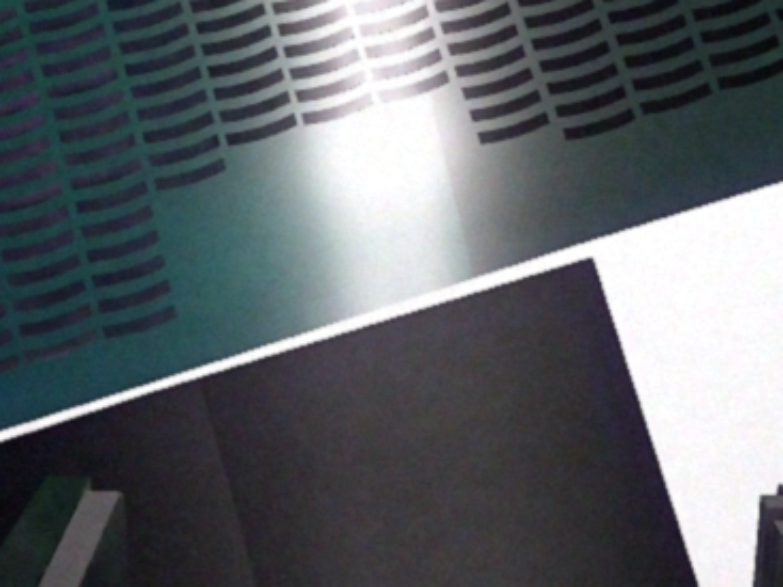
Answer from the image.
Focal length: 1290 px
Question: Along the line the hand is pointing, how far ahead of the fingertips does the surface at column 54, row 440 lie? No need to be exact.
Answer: 6 in

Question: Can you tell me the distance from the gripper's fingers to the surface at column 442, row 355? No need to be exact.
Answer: 6 in

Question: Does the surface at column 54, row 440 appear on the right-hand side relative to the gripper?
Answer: no

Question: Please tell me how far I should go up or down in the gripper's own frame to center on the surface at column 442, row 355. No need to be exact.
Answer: down 2 in

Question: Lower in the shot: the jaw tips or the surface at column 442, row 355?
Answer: the jaw tips

